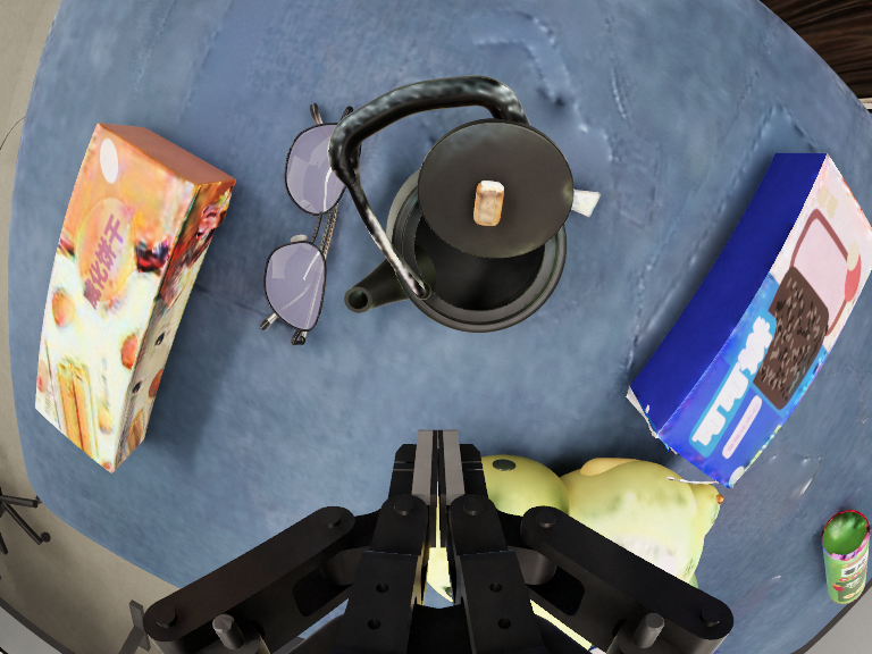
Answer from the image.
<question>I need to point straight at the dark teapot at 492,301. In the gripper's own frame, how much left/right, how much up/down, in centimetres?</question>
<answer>right by 3.2 centimetres and up by 2.6 centimetres</answer>
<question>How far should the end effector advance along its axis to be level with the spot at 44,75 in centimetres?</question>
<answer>roughly 12.3 centimetres</answer>
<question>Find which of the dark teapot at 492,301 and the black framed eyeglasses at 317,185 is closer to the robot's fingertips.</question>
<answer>the dark teapot</answer>
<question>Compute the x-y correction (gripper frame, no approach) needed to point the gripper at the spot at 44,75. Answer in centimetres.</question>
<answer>left by 30.7 centimetres and up by 21.6 centimetres</answer>
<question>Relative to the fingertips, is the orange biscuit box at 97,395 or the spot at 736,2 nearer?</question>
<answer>the orange biscuit box at 97,395</answer>
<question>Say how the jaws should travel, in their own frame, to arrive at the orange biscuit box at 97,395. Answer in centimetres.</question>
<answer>left by 22.3 centimetres, down by 2.2 centimetres and forward by 7.2 centimetres</answer>
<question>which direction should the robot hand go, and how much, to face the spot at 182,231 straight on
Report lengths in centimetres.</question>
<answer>left by 13.3 centimetres and up by 7.6 centimetres</answer>
